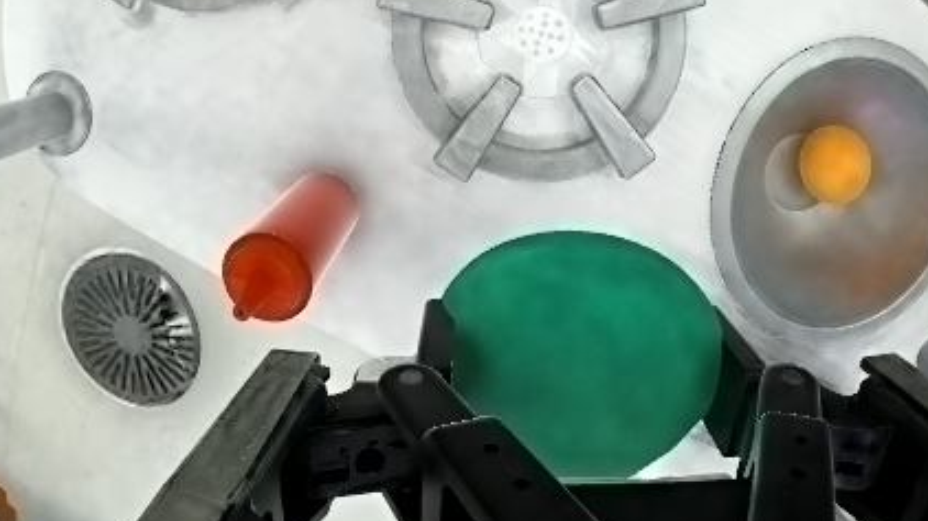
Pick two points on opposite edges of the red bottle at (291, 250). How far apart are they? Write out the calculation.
Real size ≈ 3.2 cm
Edge pixels: (259, 218), (320, 279)
Apparent size = √((320 - 259)² + (279 - 218)²) = 86 px
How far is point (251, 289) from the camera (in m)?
0.221
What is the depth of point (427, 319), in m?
0.149
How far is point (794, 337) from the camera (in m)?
0.322
